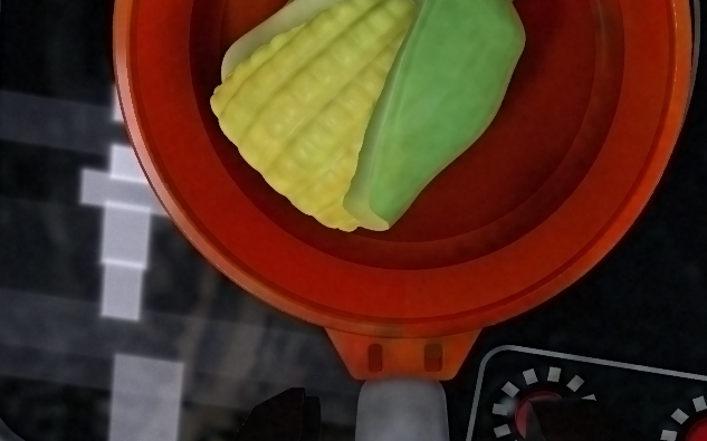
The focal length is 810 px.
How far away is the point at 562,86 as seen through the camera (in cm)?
15.1

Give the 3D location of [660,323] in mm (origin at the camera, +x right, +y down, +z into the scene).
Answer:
(63, 21, 163)

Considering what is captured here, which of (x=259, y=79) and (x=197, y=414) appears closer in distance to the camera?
(x=259, y=79)

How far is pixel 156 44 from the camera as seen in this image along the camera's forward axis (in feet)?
0.46

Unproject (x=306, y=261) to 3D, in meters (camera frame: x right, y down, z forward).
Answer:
(-0.009, 0.008, 0.153)

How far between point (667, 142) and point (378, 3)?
5.1 centimetres

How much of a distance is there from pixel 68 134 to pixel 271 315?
0.05 m

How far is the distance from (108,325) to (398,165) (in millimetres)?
82

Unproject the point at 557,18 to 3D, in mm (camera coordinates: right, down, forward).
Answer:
(38, -37, 148)

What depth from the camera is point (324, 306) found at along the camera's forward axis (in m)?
0.14

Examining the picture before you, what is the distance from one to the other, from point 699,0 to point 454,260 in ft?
0.22

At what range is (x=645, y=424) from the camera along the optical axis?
16.9 cm

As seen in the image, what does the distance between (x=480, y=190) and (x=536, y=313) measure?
0.095ft

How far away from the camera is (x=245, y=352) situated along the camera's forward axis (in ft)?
0.56

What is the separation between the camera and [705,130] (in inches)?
6.02

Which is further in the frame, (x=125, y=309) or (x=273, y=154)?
(x=125, y=309)

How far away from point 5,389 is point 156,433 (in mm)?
33

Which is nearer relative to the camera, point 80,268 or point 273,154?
point 273,154

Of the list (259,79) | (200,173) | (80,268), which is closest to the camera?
(259,79)

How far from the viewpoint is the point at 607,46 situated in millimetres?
148

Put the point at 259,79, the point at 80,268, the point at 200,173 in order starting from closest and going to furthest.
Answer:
the point at 259,79 → the point at 200,173 → the point at 80,268

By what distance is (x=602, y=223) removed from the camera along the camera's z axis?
13.5cm

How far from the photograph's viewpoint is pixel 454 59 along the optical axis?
0.12 metres
